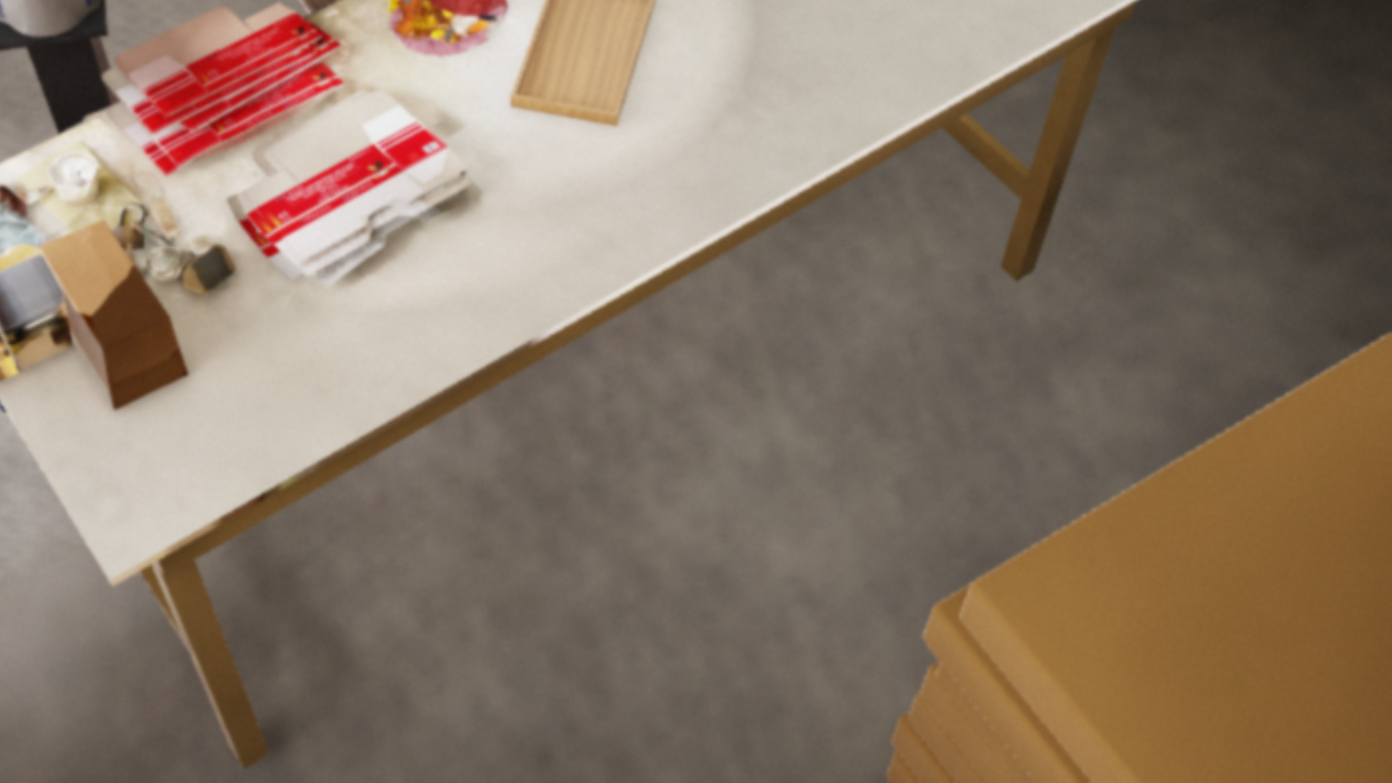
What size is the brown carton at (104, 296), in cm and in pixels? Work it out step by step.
Real span ≈ 27.4 cm
Edge pixels: (72, 232), (152, 392)
Span in pixels = √((152 − 72)² + (392 − 232)²) = 179 px
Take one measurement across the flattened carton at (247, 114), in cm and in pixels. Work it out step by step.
Real span ≈ 33.4 cm
Edge pixels: (156, 142), (344, 85)
Span in pixels = √((344 − 156)² + (142 − 85)²) = 196 px
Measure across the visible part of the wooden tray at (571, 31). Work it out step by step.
Real span ≈ 16.9 cm
Edge pixels: (541, 33), (628, 61)
Span in pixels = √((628 − 541)² + (61 − 33)²) = 91 px
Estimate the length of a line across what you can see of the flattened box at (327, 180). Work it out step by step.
Real span ≈ 32.1 cm
Edge pixels: (262, 217), (424, 126)
Span in pixels = √((424 − 262)² + (217 − 126)²) = 186 px
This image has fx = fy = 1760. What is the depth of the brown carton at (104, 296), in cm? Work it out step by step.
Distance from the camera = focal length × real span ÷ span in pixels = 1760 × 27.4 ÷ 179 = 269.4 cm
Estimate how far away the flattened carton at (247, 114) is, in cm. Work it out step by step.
Distance from the camera = focal length × real span ÷ span in pixels = 1760 × 33.4 ÷ 196 = 299.9 cm
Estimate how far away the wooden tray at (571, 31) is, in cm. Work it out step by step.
Distance from the camera = focal length × real span ÷ span in pixels = 1760 × 16.9 ÷ 91 = 326.9 cm
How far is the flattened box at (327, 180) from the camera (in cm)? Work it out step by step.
Distance from the camera = focal length × real span ÷ span in pixels = 1760 × 32.1 ÷ 186 = 303.7 cm
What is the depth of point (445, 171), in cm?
291.3
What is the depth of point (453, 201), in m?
2.93
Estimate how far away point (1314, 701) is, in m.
2.15
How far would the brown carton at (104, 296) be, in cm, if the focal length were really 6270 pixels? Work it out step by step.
Distance from the camera = focal length × real span ÷ span in pixels = 6270 × 27.4 ÷ 179 = 959.8 cm
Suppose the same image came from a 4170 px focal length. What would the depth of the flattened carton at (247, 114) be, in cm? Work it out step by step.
Distance from the camera = focal length × real span ÷ span in pixels = 4170 × 33.4 ÷ 196 = 710.6 cm
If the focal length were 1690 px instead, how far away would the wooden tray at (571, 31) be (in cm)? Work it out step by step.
Distance from the camera = focal length × real span ÷ span in pixels = 1690 × 16.9 ÷ 91 = 313.9 cm
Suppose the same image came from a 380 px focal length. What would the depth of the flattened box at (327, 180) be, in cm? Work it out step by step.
Distance from the camera = focal length × real span ÷ span in pixels = 380 × 32.1 ÷ 186 = 65.6 cm
